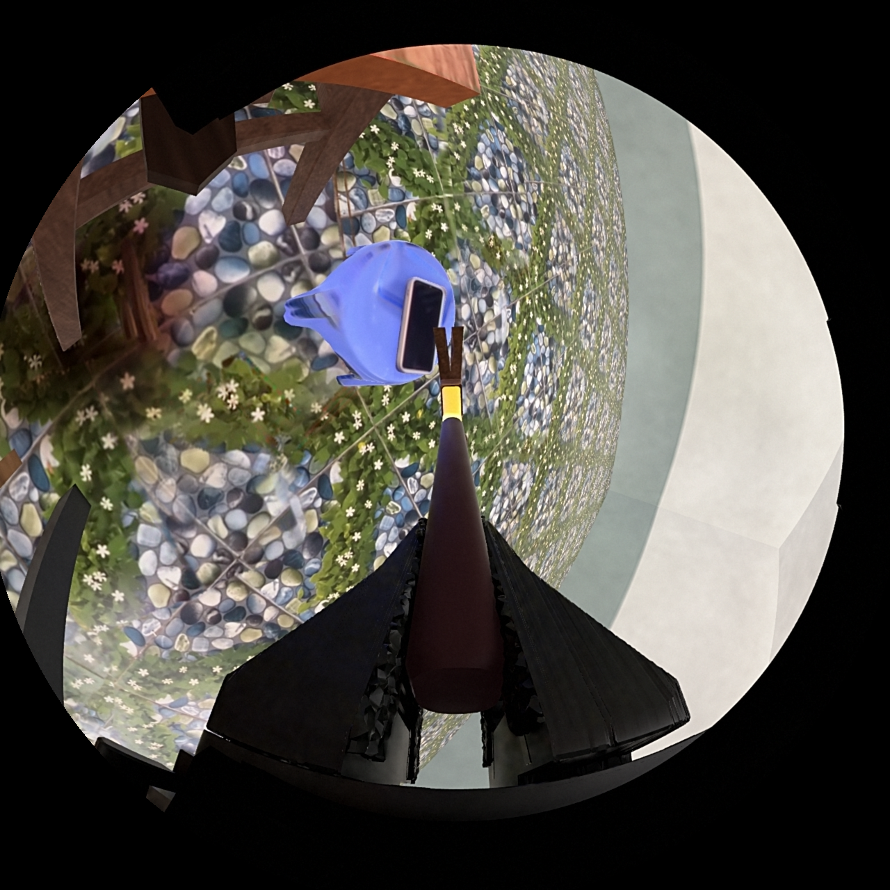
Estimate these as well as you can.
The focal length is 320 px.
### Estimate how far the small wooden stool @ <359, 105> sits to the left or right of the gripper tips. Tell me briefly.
0.071 metres left, more or less.

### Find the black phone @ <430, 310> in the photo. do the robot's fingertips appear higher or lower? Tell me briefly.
In the photo, the robot's fingertips appear lower than the black phone @ <430, 310>.

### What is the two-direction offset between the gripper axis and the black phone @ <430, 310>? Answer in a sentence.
Go 0.035 metres left and 0.043 metres up.

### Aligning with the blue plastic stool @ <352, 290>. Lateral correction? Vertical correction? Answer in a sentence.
Translate 0.126 metres left and 0.077 metres up.

